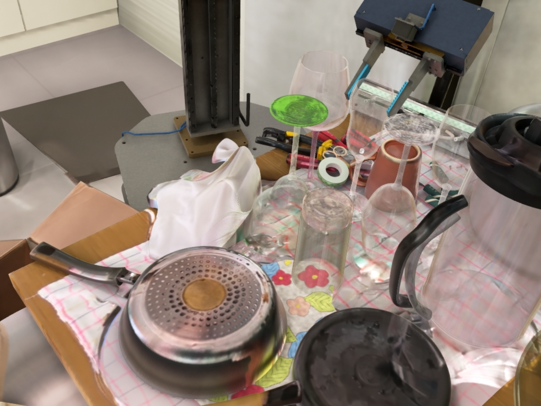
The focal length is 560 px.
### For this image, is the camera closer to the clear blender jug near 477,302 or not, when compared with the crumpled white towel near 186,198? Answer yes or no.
yes

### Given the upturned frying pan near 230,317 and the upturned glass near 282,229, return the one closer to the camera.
upturned frying pan

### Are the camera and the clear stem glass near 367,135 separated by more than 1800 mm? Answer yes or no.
no

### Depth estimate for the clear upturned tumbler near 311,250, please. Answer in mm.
683

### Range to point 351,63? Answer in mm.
1663

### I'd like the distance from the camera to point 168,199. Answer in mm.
832

